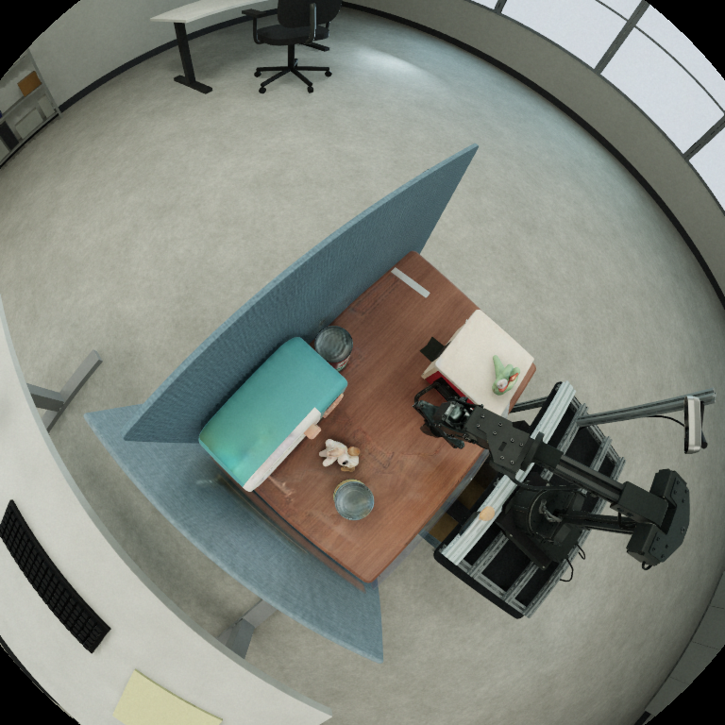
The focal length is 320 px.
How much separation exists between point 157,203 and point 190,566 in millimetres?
1809

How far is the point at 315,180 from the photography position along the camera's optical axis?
58.97 inches

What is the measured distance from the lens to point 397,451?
0.56m

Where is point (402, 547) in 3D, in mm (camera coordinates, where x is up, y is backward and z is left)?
(-344, -519, -75)

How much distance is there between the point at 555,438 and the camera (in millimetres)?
652

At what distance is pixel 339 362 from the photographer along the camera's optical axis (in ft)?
1.67

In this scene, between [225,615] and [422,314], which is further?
[225,615]

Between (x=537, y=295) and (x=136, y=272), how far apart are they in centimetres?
208.4

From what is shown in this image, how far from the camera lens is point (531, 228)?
1651mm

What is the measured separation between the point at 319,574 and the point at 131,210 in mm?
1941

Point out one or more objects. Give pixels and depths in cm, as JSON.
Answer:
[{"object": "green plush toy", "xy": [506, 382], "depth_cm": 47.4}]

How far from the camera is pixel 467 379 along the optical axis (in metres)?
0.51

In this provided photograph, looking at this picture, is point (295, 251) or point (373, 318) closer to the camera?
point (373, 318)

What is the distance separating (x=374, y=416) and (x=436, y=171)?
16.85 inches

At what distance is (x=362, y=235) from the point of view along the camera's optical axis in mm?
389

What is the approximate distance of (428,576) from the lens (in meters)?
1.10

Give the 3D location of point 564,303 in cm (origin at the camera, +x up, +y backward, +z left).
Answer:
(33.8, -154.1, -115.5)

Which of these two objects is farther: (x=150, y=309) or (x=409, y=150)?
(x=409, y=150)
